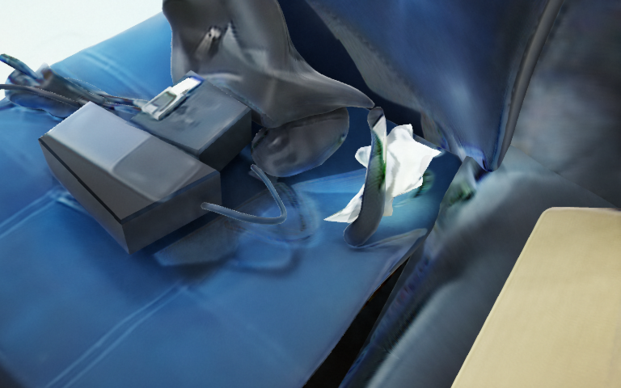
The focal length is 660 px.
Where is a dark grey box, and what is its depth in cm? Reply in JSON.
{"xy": [196, 120], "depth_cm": 58.0}
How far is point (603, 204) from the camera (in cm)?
66.1
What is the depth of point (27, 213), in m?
0.564
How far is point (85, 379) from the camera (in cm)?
47.9
